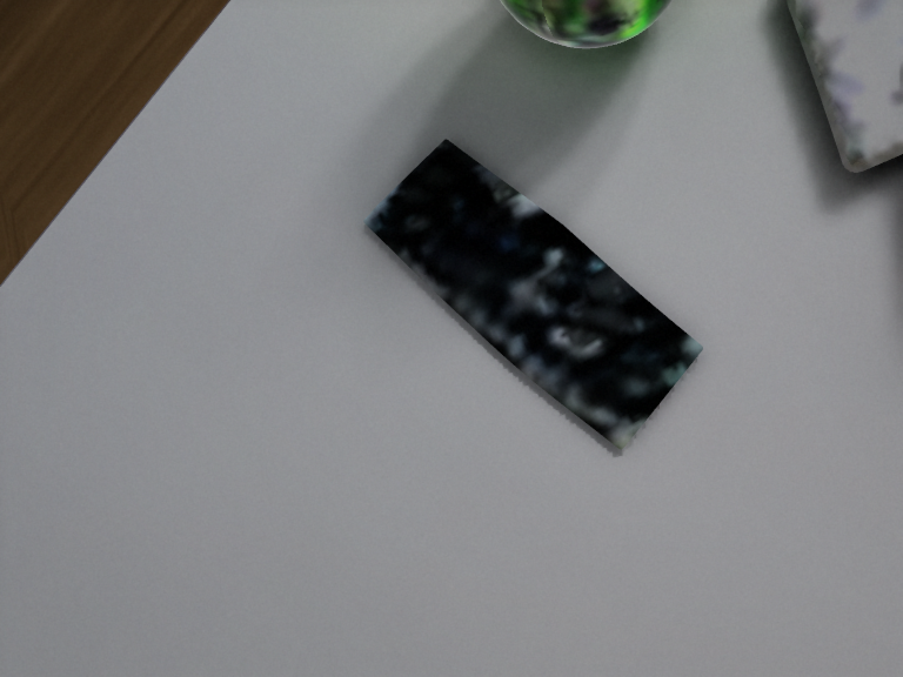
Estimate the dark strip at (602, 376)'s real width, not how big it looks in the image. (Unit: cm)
4.1 cm.
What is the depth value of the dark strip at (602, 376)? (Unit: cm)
48.4 cm.
